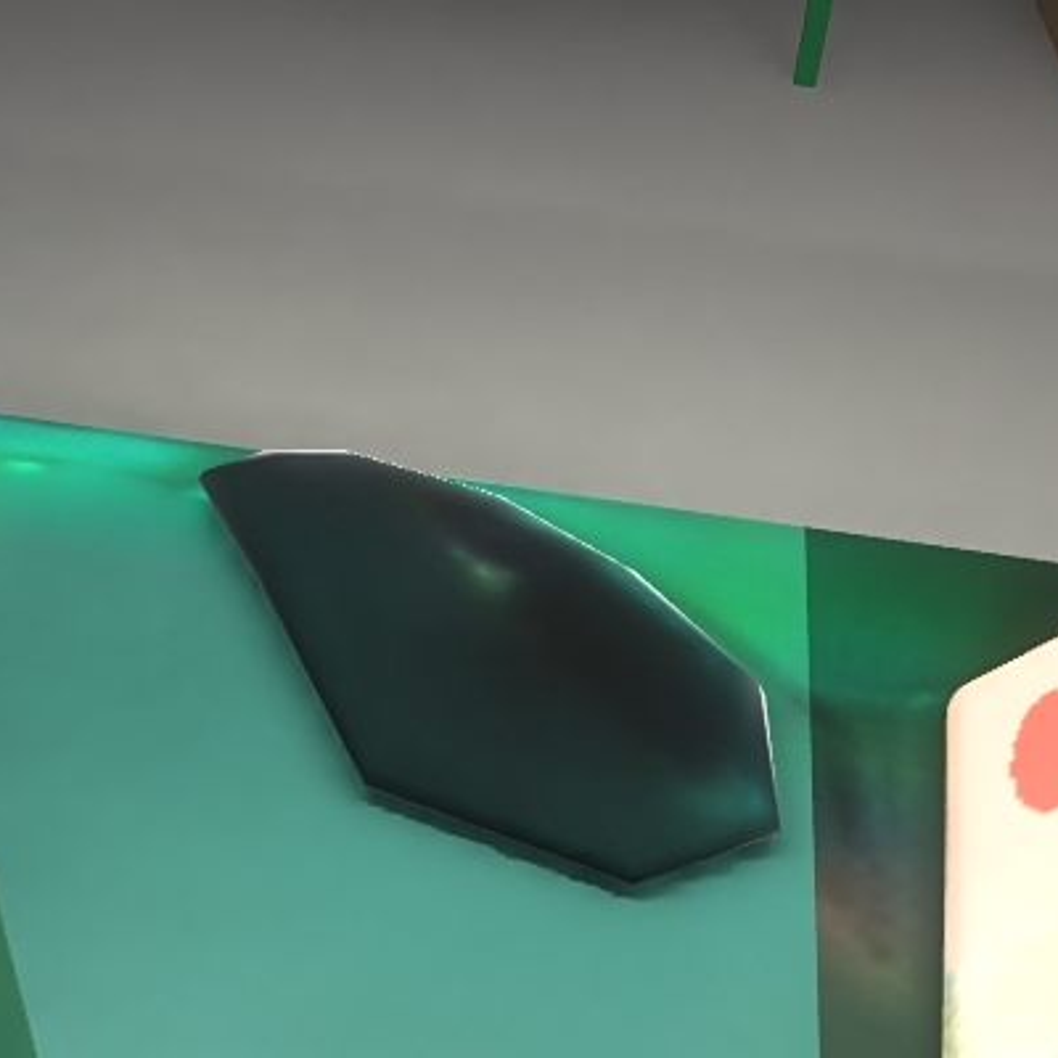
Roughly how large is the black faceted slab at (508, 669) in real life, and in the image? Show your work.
True size ≈ 20.3 cm
Edges: (256, 577), (771, 766)
Size in the image = √((771 - 256)² + (766 - 577)²) = 549 px
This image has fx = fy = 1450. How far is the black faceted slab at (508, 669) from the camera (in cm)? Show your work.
Distance from the camera = focal length · true size / size in the image = 1450 · 20.3 / 549 = 53.6 cm
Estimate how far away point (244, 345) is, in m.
2.095
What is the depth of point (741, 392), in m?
2.074
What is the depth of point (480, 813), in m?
0.470
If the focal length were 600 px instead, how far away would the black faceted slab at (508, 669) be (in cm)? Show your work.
Distance from the camera = focal length · true size / size in the image = 600 · 20.3 / 549 = 22.2 cm
